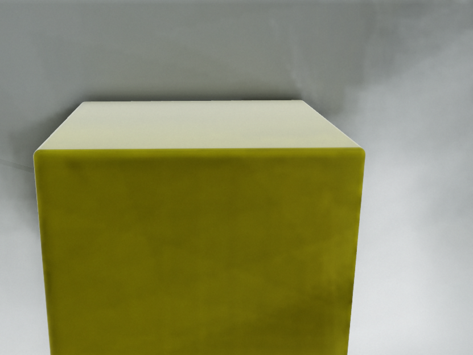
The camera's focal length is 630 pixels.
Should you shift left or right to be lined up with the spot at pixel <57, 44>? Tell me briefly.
Left, as far as I can tell.

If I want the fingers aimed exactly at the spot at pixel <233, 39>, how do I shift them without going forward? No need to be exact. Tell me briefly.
Slide 0.01 meters right and 0.04 meters up.

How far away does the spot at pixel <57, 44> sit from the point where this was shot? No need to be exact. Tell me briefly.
Close to 0.13 meters.

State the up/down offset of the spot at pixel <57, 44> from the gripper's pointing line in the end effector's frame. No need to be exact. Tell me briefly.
Roughly 0.04 meters up.

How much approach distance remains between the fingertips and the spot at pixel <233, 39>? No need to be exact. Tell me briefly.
Estimated 0.04 meters.

